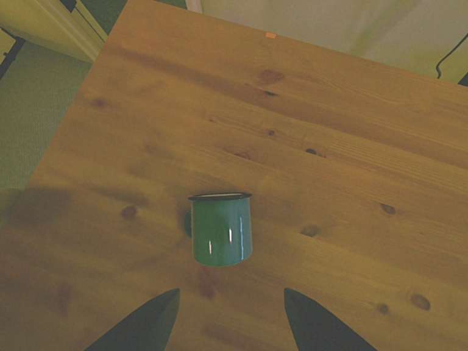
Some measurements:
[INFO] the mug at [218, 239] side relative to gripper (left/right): left
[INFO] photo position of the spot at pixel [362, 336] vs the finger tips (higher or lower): lower
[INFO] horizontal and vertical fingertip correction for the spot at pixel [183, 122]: left: 93 millimeters; up: 205 millimeters
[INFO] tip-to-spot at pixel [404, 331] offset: right: 259 millimeters; down: 135 millimeters; forward: 136 millimeters
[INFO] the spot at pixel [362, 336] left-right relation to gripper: right
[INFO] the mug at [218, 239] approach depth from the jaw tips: 58 millimeters
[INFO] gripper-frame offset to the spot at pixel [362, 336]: right: 195 millimeters; down: 141 millimeters; forward: 136 millimeters
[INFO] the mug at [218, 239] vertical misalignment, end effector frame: up: 22 millimeters
